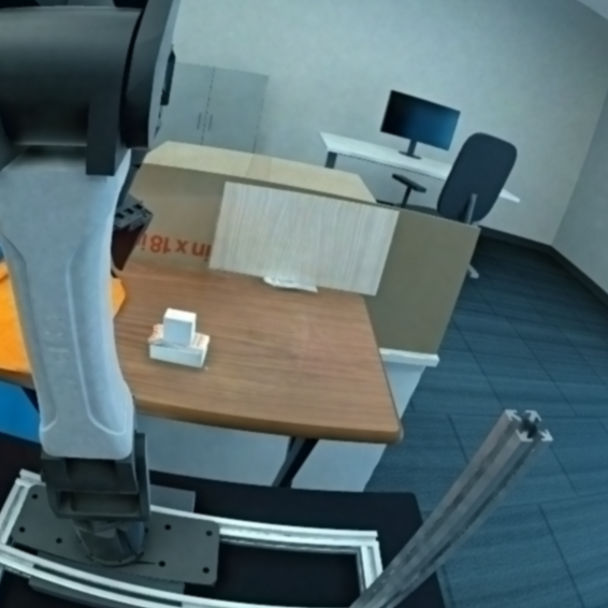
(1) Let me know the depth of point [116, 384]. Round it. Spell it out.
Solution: Twenty-five centimetres
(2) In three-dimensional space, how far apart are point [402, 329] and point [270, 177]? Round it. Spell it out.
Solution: Forty-one centimetres
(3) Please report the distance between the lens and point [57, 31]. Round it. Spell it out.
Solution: Eleven centimetres
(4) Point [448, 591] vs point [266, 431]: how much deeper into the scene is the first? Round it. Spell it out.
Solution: Fifty-three centimetres
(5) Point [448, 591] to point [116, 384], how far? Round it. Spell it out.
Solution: One hundred twenty-two centimetres
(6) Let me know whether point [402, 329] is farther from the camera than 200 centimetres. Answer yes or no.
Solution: No
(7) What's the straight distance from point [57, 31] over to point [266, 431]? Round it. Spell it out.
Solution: Forty-two centimetres
